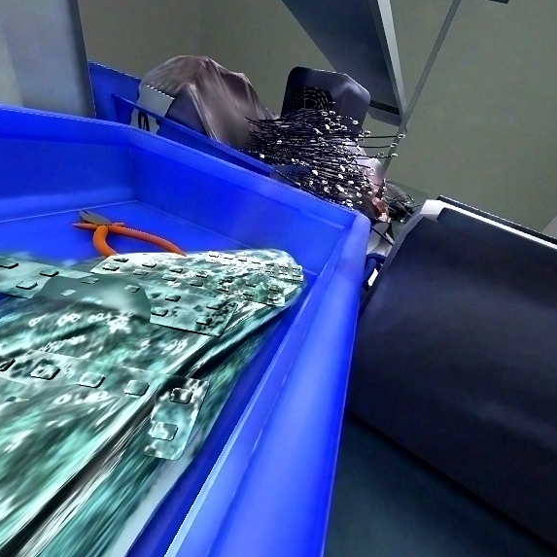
Point (243, 310) is more remote from the camera than point (64, 347) by 3.3 cm.
The distance between the lens and the mottled rectangular strip at pixel (183, 402) is 7.3 cm.
A straight line from the mottled rectangular strip at pixel (183, 402) to point (429, 401) would be 8.6 cm long.
Point (531, 272) has a depth from the camera of 5.4 cm.
Point (531, 272) and point (243, 310) are 10.8 cm apart.
The camera sees point (537, 530) at a depth of 7.0 cm.
The distance from point (495, 439) to point (390, 264) is 7.3 cm.
The estimated distance from point (537, 530) to point (64, 347) is 18.4 cm.
